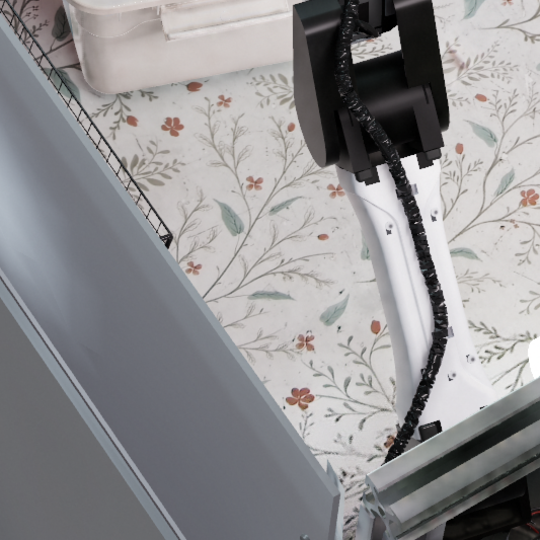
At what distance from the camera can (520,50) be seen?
9.755 feet

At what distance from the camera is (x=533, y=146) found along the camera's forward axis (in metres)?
2.932

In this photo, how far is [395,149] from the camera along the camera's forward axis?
2.564m

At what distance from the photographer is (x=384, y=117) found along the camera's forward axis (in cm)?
256.9

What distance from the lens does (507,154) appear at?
2.927 metres

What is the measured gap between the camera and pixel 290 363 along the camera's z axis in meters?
2.833

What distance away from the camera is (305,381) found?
282.6 cm

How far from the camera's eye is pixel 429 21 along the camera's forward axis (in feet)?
8.362

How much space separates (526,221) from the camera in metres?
2.900
